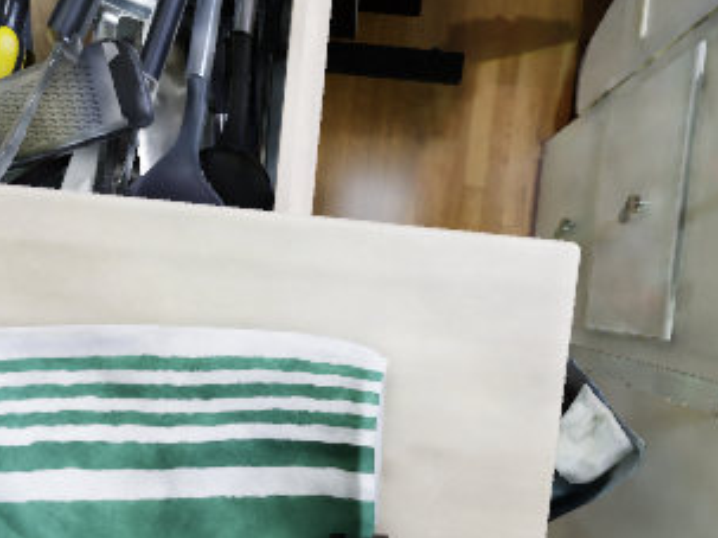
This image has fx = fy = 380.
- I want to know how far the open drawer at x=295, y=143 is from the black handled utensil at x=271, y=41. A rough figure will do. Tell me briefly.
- Approximately 14 cm.
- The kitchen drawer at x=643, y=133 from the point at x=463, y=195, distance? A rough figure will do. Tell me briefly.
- roughly 44 cm
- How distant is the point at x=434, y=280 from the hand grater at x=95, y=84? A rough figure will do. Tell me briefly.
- I get 30 cm.
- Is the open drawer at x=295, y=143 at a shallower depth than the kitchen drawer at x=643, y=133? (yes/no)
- yes
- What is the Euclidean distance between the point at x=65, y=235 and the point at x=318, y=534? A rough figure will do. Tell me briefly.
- Best guess: 16 cm.
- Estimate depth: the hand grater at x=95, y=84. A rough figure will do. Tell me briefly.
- That's 29 cm.
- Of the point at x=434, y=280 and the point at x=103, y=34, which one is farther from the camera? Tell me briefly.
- The point at x=103, y=34 sits farther back.
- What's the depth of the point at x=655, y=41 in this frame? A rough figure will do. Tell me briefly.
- It's 71 cm away.
